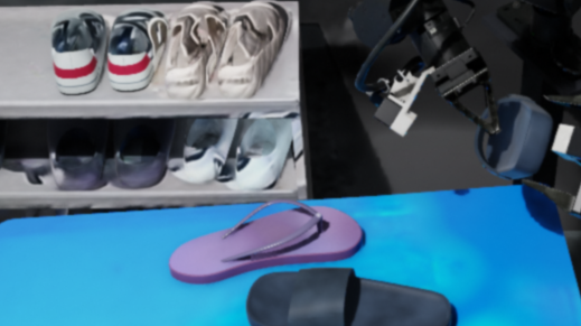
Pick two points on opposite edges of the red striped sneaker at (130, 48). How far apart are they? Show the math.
Real span ≈ 8.9 cm
Endpoints: (108, 44), (161, 54)
Span in pixels = √((161 − 108)² + (54 − 44)²) = 54 px
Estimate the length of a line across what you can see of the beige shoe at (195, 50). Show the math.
Real span ≈ 8.4 cm
Endpoints: (169, 45), (219, 55)
Span in pixels = √((219 − 169)² + (55 − 45)²) = 51 px
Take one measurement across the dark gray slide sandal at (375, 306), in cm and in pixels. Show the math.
Real span ≈ 25.6 cm
Endpoints: (246, 303), (450, 308)
Span in pixels = √((450 − 246)² + (308 − 303)²) = 204 px
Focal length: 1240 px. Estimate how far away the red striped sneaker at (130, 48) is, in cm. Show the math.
Depth = focal length × real span ÷ span in pixels = 1240 × 8.9 ÷ 54 = 204.4 cm
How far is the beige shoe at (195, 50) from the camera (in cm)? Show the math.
Depth = focal length × real span ÷ span in pixels = 1240 × 8.4 ÷ 51 = 204.2 cm
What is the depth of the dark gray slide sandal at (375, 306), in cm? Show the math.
Depth = focal length × real span ÷ span in pixels = 1240 × 25.6 ÷ 204 = 155.6 cm
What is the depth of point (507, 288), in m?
1.59
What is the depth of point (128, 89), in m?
1.96
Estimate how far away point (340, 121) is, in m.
2.50
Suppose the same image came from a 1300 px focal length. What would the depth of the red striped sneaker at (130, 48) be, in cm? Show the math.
Depth = focal length × real span ÷ span in pixels = 1300 × 8.9 ÷ 54 = 214.3 cm
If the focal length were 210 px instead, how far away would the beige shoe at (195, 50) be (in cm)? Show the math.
Depth = focal length × real span ÷ span in pixels = 210 × 8.4 ÷ 51 = 34.6 cm
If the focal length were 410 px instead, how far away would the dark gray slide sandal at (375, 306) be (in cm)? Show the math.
Depth = focal length × real span ÷ span in pixels = 410 × 25.6 ÷ 204 = 51.5 cm
